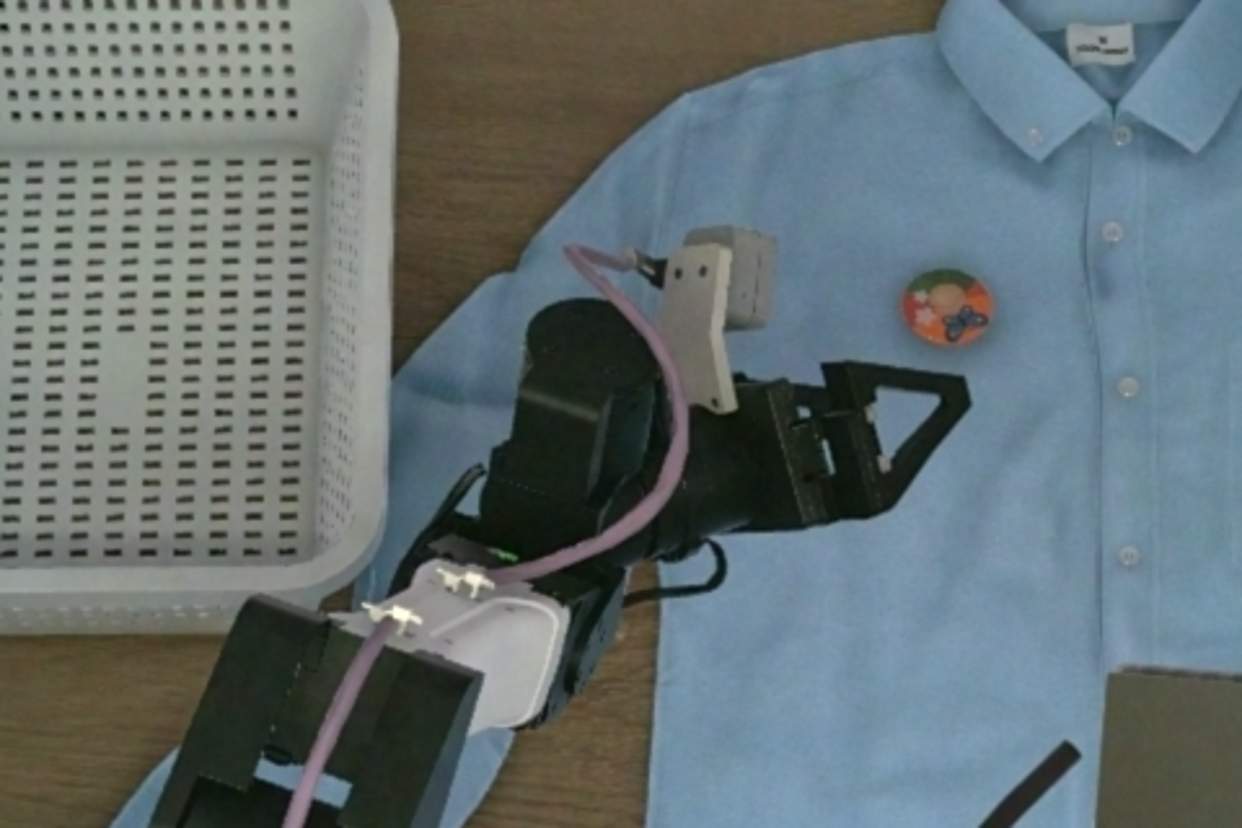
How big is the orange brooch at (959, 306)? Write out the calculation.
Physical size ≈ 4.4 cm
Edge pixels: (903, 306), (993, 306)
Size in the image = 993 − 903 = 90 px
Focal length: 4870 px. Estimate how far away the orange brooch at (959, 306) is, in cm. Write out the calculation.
Distance from the camera = focal length × physical size / size in the image = 4870 × 4.4 / 90 = 238.1 cm
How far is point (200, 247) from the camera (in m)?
2.369
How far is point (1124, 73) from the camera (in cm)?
241.4
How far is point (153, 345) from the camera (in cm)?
234.1
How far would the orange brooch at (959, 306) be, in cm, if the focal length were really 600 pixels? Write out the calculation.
Distance from the camera = focal length × physical size / size in the image = 600 × 4.4 / 90 = 29.3 cm
